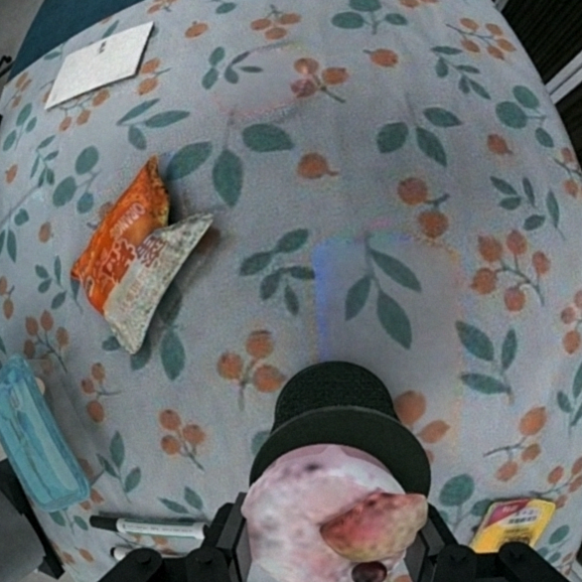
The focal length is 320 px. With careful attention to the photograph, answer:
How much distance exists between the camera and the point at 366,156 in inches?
8.72

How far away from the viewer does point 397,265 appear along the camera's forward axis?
0.217 metres

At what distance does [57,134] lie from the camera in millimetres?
257

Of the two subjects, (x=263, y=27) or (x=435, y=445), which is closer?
(x=435, y=445)

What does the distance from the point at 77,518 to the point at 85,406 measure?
6.56 inches

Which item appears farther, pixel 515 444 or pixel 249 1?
pixel 249 1

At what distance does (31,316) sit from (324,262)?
300 millimetres

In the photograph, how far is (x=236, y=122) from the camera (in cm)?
23.3

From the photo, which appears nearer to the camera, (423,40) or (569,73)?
(423,40)

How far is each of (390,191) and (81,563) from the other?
1.857 ft

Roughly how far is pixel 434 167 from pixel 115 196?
10.53 inches

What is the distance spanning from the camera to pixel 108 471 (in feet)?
0.781

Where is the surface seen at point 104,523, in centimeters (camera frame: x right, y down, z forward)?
(-19.7, 23.1, 22.1)

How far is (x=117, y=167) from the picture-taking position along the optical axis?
24.4 centimetres

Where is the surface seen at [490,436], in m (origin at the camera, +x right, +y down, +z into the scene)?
(0.162, 0.120, 0.204)

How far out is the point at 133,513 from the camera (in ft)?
0.770

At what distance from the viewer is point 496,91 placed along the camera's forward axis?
0.691 feet
